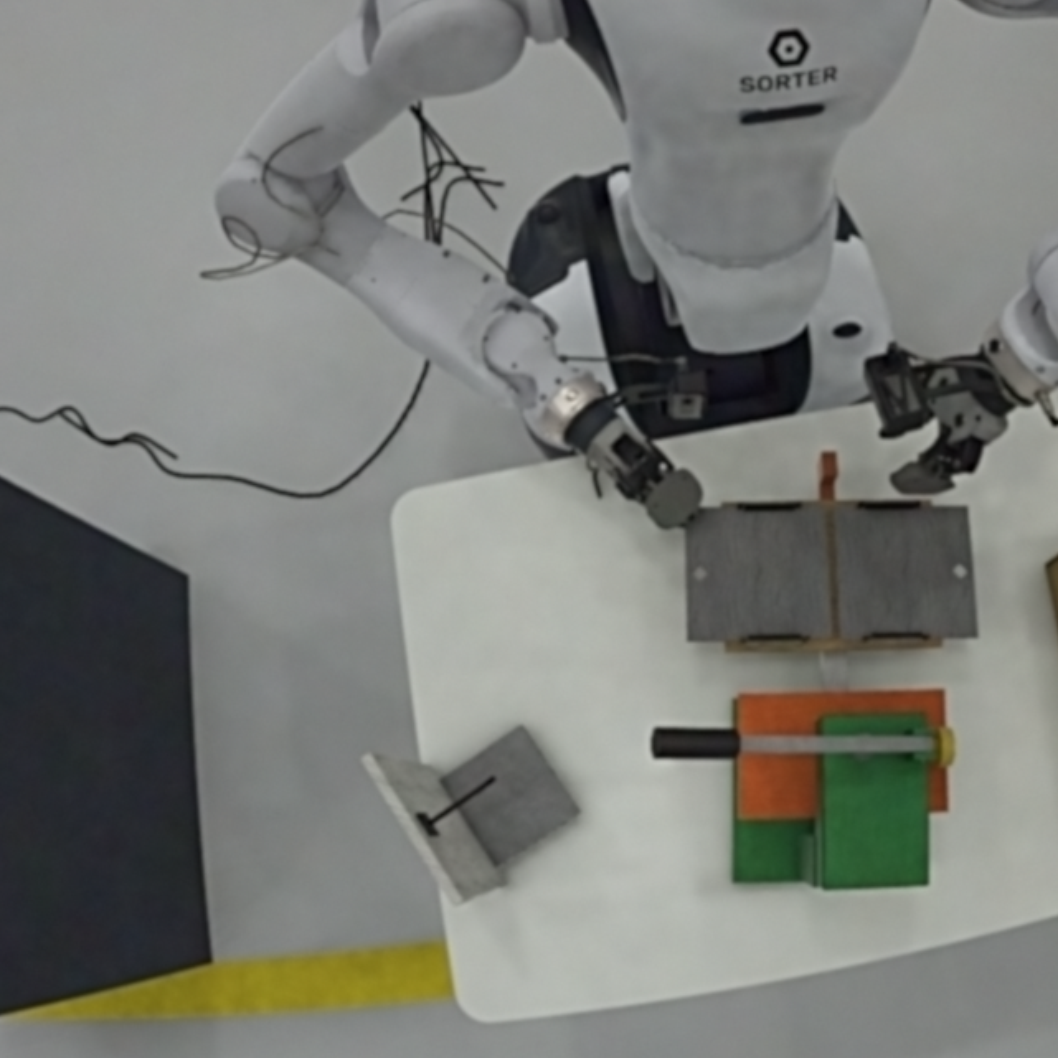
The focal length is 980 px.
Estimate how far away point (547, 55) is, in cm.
206.9
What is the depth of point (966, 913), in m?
0.912
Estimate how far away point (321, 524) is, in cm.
186.7
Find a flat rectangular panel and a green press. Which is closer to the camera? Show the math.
Flat rectangular panel: at (778, 563), depth ≈ 94.4 cm
Green press: at (844, 756), depth ≈ 79.3 cm
Compare the depths: 79.3 < 94.4
Closer: green press
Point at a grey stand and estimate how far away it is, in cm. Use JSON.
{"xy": [500, 804], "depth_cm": 98.9}
